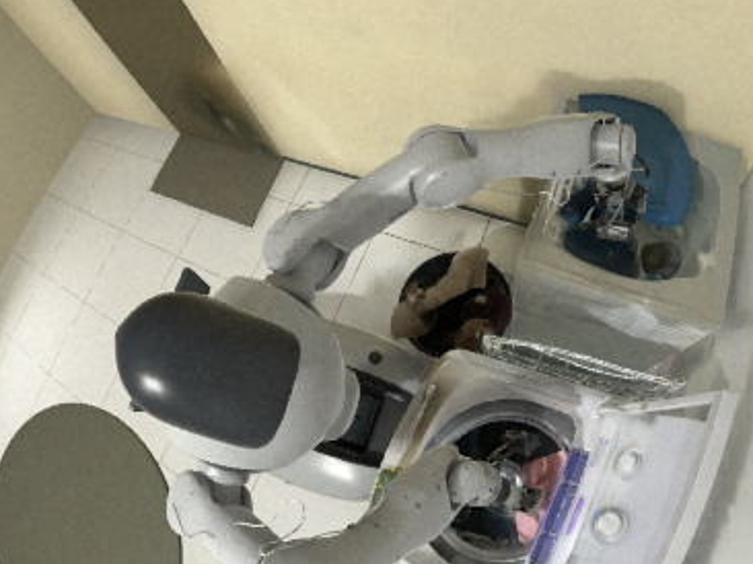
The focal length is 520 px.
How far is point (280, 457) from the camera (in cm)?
76.1
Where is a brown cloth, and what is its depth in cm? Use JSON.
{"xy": [420, 324], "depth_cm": 163.7}
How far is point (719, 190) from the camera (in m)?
1.161
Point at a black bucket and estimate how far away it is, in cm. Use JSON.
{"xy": [422, 272], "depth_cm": 177.1}
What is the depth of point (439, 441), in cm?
117.5
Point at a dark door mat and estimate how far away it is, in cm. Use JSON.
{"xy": [247, 219], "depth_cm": 254.6}
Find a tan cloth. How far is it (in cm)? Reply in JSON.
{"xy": [451, 285], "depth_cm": 164.8}
